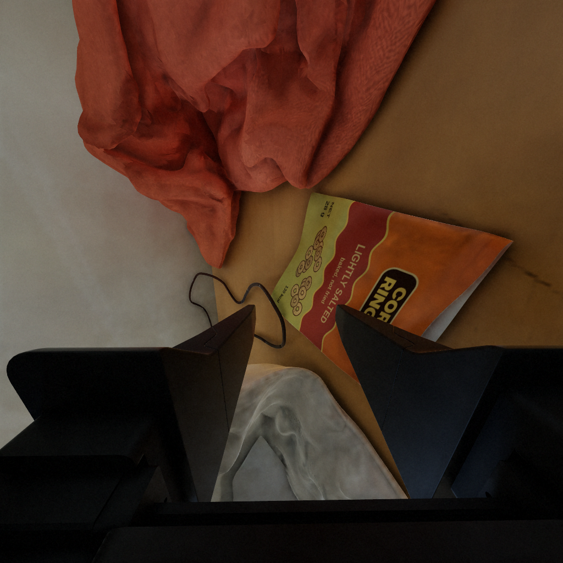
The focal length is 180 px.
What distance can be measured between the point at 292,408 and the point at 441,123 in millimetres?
305

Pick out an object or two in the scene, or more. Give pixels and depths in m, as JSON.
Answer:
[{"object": "dark cord", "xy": [283, 340], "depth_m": 0.201}]

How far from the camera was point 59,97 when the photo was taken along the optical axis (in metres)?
0.254

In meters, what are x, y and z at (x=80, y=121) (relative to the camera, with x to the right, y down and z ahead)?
(-0.169, -0.135, 0.155)

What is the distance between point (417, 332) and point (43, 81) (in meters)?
0.513

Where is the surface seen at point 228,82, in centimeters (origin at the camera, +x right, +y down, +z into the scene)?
(-4.5, -16.9, 15.6)

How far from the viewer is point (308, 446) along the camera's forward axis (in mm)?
223

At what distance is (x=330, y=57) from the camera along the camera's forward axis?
4.55 inches

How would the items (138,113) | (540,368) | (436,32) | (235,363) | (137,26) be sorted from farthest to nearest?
(138,113), (137,26), (436,32), (235,363), (540,368)

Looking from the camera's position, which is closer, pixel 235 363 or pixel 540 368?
pixel 540 368

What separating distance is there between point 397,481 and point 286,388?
12.3 centimetres

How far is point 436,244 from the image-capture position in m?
0.109

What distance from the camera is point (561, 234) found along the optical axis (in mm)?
81

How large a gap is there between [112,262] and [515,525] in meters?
0.433

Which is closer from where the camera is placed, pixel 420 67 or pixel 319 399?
pixel 420 67

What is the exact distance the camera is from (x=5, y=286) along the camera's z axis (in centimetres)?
24.5

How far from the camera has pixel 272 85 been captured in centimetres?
12.7

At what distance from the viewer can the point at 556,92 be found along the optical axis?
0.076 m
